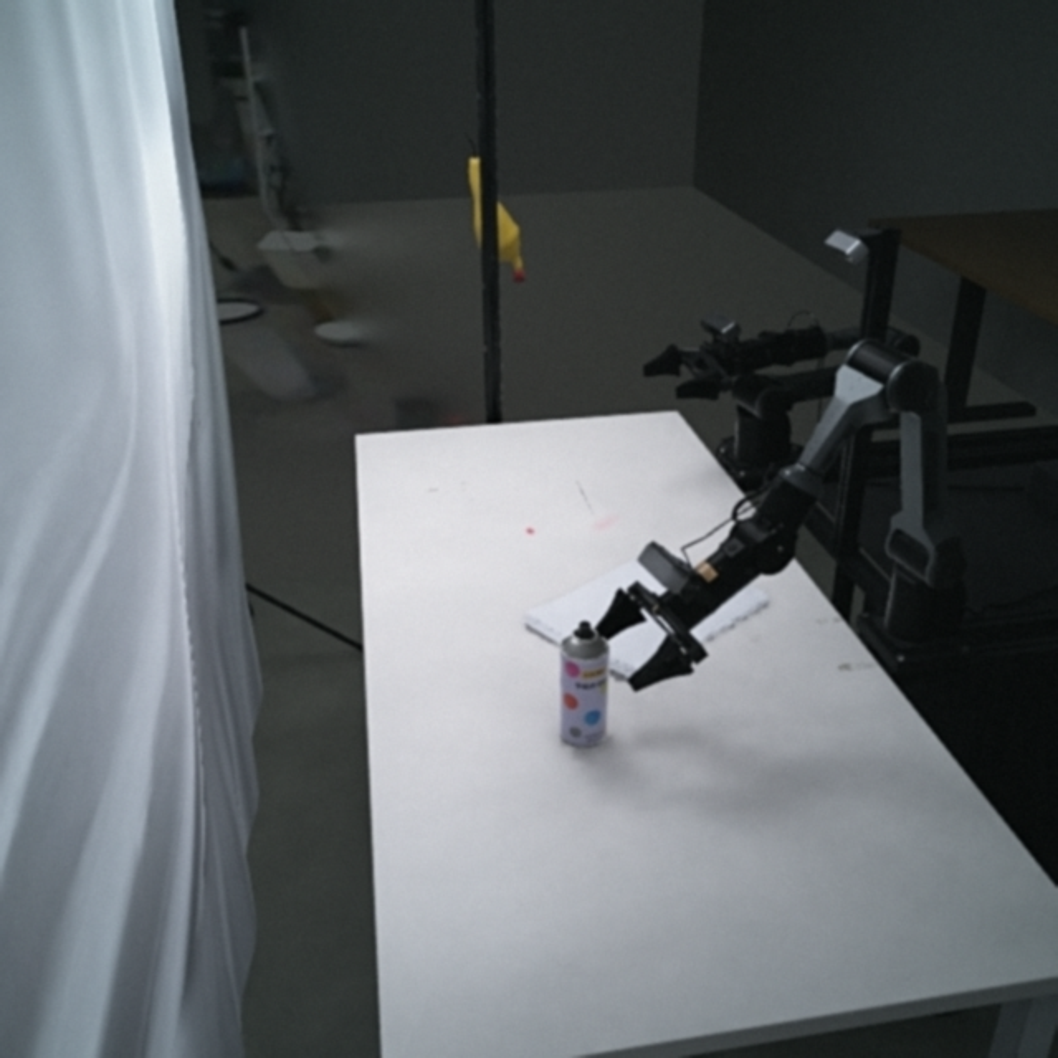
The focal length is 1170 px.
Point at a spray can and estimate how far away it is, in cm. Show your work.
Position in the image: (586, 690)
Endpoints: (559, 683), (608, 685)
Span in pixels = √((608 - 559)² + (685 - 683)²) = 49 px
Actual span ≈ 5.9 cm
Depth = focal length · actual span / span in pixels = 1170 · 5.9 / 49 = 140.9 cm
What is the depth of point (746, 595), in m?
1.73
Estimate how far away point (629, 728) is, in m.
1.47
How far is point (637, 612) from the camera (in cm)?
147.0
